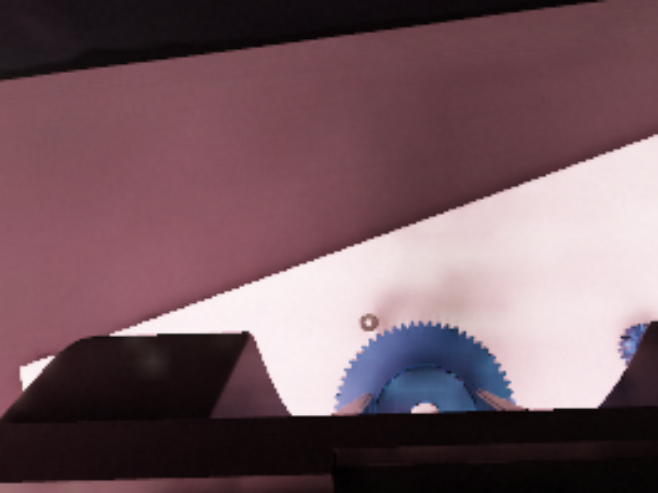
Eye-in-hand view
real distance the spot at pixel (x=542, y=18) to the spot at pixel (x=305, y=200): 165 millimeters
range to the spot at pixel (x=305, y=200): 236 millimeters
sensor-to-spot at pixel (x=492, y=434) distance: 34 millimeters
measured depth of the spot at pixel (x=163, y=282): 240 millimeters
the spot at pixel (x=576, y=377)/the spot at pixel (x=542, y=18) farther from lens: The spot at pixel (x=542, y=18)
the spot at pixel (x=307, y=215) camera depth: 234 millimeters
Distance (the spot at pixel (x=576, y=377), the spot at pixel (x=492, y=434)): 188 millimeters
